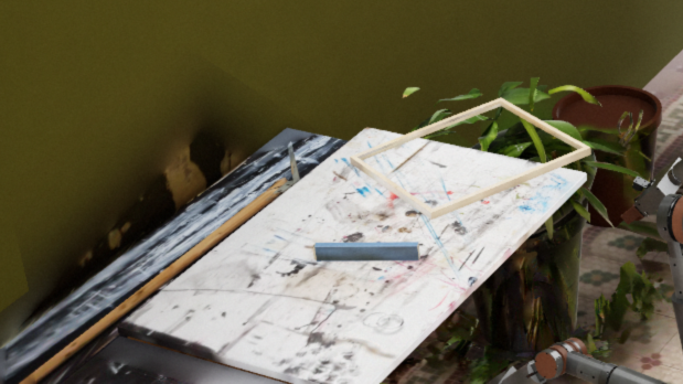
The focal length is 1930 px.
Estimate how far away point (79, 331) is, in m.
3.950
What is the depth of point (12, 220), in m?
3.899
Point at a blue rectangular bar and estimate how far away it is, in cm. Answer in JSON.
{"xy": [360, 252], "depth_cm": 403.1}
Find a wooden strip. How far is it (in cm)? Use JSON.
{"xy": [91, 338], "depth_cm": 389.0}
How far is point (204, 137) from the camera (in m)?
4.401
